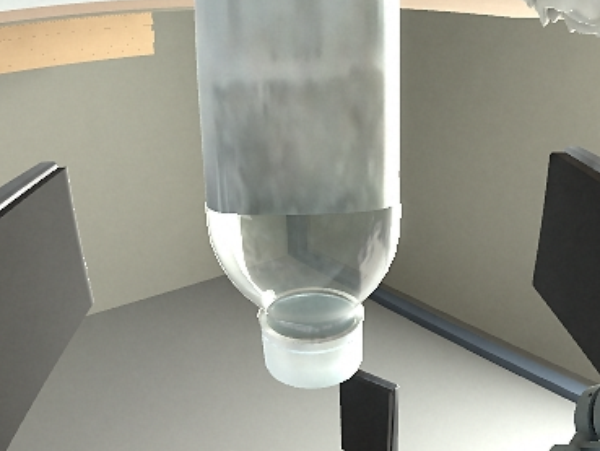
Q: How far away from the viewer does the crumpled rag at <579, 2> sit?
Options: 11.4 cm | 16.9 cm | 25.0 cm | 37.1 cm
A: 37.1 cm
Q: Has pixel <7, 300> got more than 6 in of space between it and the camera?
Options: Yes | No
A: No
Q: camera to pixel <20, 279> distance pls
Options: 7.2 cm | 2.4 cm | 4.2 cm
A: 7.2 cm
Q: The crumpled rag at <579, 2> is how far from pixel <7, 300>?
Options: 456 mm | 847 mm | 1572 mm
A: 456 mm
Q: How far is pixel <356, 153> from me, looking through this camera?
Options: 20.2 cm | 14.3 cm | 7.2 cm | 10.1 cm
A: 14.3 cm
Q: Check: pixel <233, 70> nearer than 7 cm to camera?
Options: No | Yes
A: No
